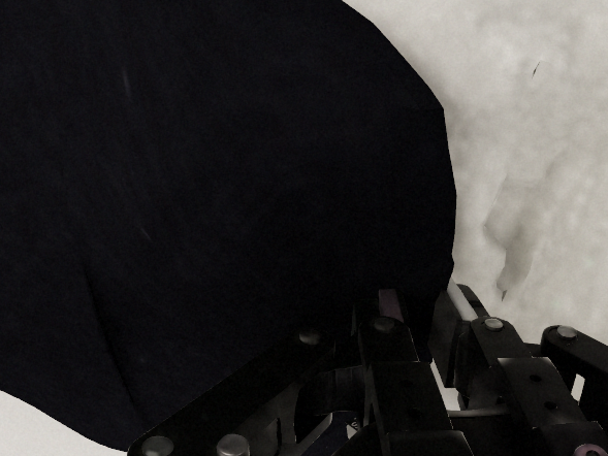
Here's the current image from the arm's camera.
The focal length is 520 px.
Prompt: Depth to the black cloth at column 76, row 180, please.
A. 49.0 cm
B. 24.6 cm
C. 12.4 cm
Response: C

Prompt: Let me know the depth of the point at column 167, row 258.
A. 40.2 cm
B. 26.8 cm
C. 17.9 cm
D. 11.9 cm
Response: D

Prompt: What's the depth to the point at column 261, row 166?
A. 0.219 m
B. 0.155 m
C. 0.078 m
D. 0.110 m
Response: D

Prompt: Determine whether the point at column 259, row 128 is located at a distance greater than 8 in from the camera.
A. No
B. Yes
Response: A

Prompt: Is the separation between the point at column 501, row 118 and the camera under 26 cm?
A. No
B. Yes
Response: B

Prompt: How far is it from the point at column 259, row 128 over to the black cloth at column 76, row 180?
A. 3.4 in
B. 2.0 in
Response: B

